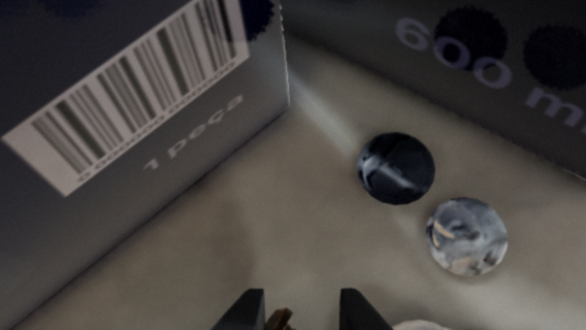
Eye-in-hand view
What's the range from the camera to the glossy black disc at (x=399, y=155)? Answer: 179 mm or so.
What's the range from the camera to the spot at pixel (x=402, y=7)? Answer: 155 mm or so.
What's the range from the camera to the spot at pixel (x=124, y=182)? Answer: 151 mm or so.
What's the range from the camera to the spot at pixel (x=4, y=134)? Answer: 111 mm or so.
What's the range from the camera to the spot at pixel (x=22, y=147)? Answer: 116 mm or so.
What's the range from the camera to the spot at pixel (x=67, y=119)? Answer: 119 mm or so.
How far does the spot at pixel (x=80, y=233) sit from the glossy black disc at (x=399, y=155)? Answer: 82 mm or so.
